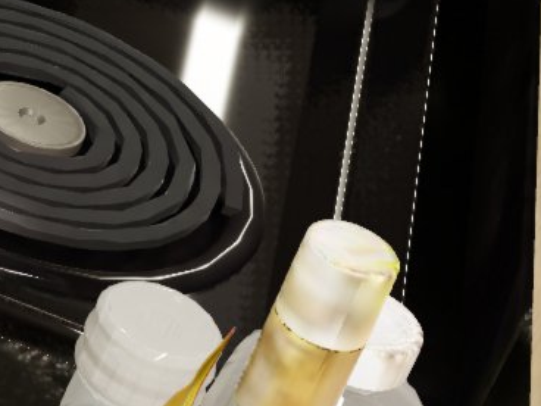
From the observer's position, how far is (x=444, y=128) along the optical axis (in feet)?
5.068

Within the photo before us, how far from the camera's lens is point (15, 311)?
4.316 ft

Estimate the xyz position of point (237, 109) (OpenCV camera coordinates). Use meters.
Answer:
(-0.015, -0.043, 1.540)

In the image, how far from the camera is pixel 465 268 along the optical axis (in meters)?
1.446

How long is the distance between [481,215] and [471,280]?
0.045 meters

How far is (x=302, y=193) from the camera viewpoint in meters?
1.493

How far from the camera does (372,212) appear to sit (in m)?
1.476

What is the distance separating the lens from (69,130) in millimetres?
1446

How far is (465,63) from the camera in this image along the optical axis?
63.23 inches

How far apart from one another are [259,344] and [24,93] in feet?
1.536

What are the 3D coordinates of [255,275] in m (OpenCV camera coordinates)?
(-0.007, 0.031, 1.427)

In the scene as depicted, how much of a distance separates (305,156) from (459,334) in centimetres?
15.8

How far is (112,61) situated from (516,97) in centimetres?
18.1

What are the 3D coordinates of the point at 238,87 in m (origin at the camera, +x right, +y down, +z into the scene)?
(-0.015, -0.053, 1.557)

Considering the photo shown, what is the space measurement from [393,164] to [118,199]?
0.512 ft

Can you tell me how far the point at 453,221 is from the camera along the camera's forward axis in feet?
4.846

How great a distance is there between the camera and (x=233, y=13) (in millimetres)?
1615

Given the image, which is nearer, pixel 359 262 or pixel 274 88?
pixel 359 262

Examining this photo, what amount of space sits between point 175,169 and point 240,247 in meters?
0.048
